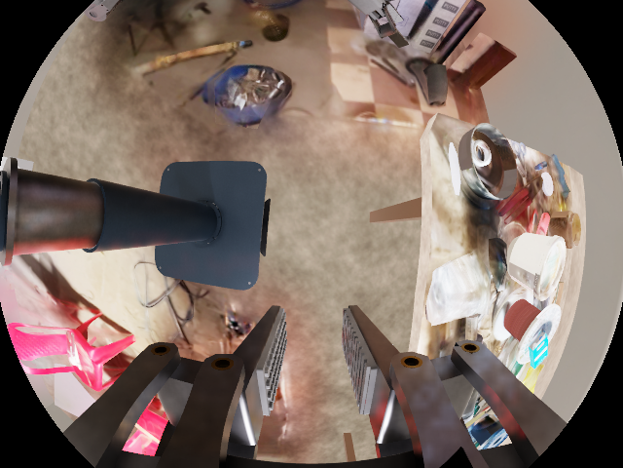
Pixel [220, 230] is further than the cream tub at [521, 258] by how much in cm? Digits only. 58.8
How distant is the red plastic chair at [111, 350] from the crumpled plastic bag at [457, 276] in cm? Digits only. 178.5
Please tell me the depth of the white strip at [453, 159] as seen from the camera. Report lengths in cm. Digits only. 29.7
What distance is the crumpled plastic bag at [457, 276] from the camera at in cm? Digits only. 26.4
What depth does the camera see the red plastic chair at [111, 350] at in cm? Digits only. 86.6
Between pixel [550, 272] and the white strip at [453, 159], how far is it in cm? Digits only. 27.6
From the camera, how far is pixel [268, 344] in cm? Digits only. 6.8
